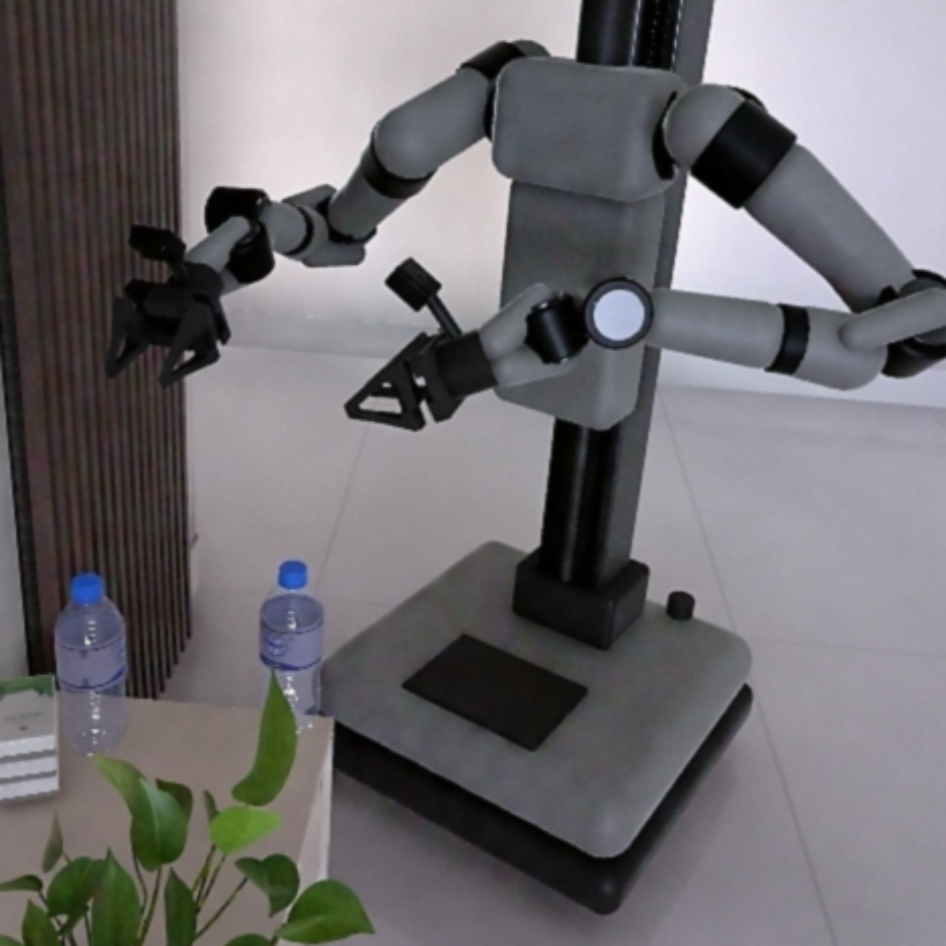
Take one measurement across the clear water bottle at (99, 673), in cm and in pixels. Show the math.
Real span ≈ 6.7 cm
Edges: (57, 676), (127, 672)
Span in pixels = √((127 - 57)² + (676 - 672)²) = 70 px
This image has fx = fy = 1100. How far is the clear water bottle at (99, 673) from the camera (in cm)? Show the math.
Depth = focal length · real span / span in pixels = 1100 · 6.7 / 70 = 105.3 cm
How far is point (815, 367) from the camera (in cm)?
98.0
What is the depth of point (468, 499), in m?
2.343
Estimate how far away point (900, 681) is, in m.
1.841
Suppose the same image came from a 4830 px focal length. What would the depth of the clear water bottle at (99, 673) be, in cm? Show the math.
Depth = focal length · real span / span in pixels = 4830 · 6.7 / 70 = 462.3 cm
